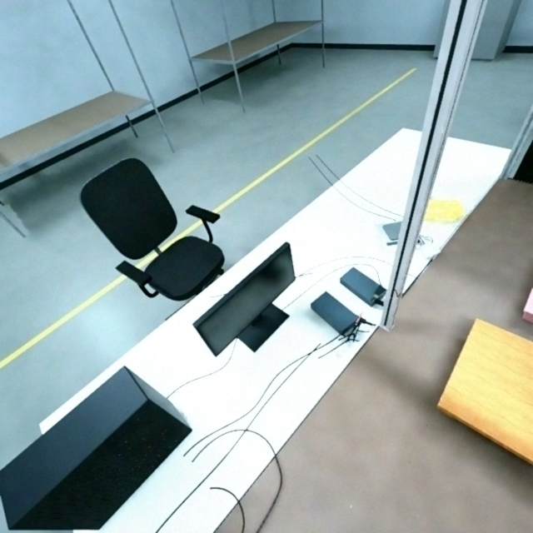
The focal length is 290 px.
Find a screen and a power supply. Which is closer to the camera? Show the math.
Screen: at (252, 300), depth ~ 110.7 cm
Power supply: at (358, 286), depth ~ 125.9 cm
Comparison: 110.7 < 125.9
Closer: screen
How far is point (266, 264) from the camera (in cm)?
107.1
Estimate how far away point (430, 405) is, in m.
0.952
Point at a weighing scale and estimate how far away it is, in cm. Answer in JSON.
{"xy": [382, 234], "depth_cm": 145.1}
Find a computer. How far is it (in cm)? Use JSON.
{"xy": [77, 497], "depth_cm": 74.7}
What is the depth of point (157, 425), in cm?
86.0
